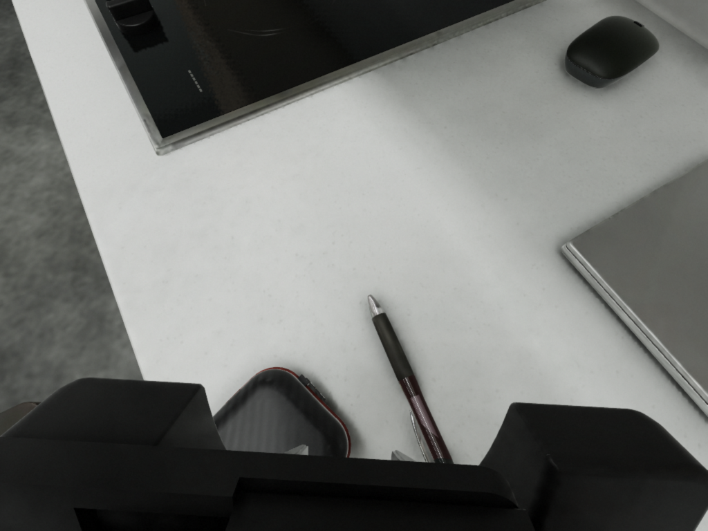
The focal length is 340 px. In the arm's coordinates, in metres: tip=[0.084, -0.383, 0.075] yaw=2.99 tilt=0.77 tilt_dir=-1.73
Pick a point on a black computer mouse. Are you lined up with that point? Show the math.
Black computer mouse: pixel (594, 63)
Where the gripper would land if lowered vertically: (348, 445)
Gap right in the picture ≈ 0.210 m
Gap up in the picture ≈ 0.326 m
Picture right, in the arm's axes = (cos(yaw), sin(yaw)) = (cos(2.99), sin(2.99)) = (-0.989, 0.151)
Picture up, in the arm's axes = (-sin(yaw), cos(yaw)) = (-0.151, -0.989)
Move = gap right × picture right + gap up × picture up = 0.210 × (-0.989, 0.151) + 0.326 × (-0.151, -0.989) = (-0.257, -0.291) m
New position = tip + move = (0.084, -0.383) + (-0.257, -0.291) = (-0.173, -0.674) m
Length of the move = √((-0.257)² + (-0.291)²) = 0.388 m
Lined up (within 0.02 m)? 0.388 ≥ 0.02, so no
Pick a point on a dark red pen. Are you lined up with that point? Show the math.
Dark red pen: pixel (435, 440)
Where the gripper would land if lowered vertically: (348, 445)
Gap right in the picture ≈ 0.051 m
Gap up in the picture ≈ 0.005 m
Picture right, in the arm's axes = (cos(yaw), sin(yaw)) = (cos(2.99), sin(2.99)) = (-0.989, 0.151)
Picture up, in the arm's axes = (-sin(yaw), cos(yaw)) = (-0.151, -0.989)
Move = gap right × picture right + gap up × picture up = 0.051 × (-0.989, 0.151) + 0.005 × (-0.151, -0.989) = (-0.051, 0.003) m
New position = tip + move = (0.084, -0.383) + (-0.051, 0.003) = (0.033, -0.380) m
Length of the move = √((-0.051)² + 0.003²) = 0.051 m
Lined up (within 0.02 m)? 0.051 ≥ 0.02, so no
